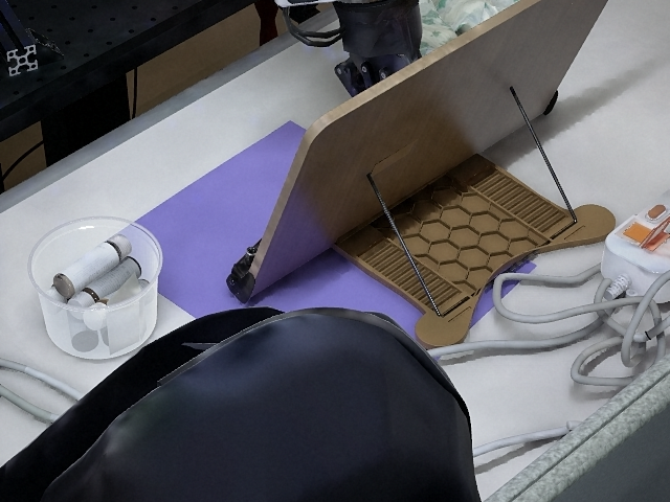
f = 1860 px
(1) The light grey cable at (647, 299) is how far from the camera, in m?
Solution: 1.5
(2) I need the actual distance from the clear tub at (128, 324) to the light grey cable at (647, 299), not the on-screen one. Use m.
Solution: 0.4
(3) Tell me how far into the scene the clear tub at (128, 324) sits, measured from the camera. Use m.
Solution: 1.6
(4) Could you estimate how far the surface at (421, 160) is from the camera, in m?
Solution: 1.7
